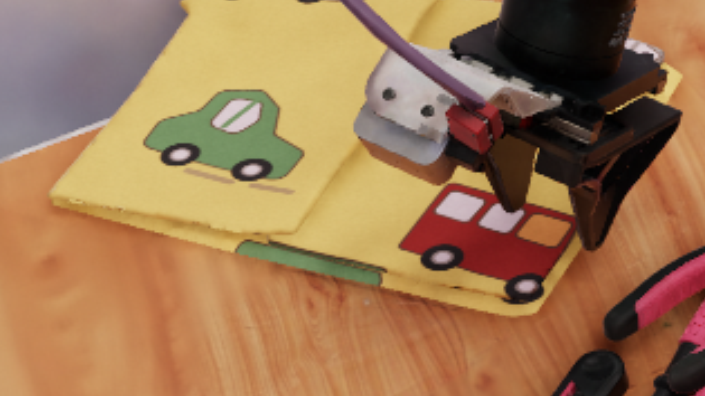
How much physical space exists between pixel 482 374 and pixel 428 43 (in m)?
0.218

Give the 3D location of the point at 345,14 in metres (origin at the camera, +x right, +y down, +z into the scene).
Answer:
(-0.003, -0.096, 1.464)

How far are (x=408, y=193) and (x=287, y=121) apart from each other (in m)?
0.087

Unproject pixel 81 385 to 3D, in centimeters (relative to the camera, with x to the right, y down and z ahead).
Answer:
(-13.0, 9.1, 135.0)

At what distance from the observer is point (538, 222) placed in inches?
52.67

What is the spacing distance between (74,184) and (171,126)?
0.058 meters

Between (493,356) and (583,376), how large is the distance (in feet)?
0.182

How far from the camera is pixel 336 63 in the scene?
4.741ft

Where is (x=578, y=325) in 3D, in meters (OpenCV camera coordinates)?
(0.105, 0.059, 1.298)

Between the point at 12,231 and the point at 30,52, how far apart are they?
0.422 ft

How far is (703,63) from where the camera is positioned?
1398 mm

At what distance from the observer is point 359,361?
1317 mm

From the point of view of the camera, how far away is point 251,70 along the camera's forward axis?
1.461m

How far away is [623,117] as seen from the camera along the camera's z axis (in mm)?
1238

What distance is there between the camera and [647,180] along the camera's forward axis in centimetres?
135.2

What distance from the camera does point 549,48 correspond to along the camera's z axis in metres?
1.196

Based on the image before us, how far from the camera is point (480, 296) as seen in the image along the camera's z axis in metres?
1.321

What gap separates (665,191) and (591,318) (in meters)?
0.084
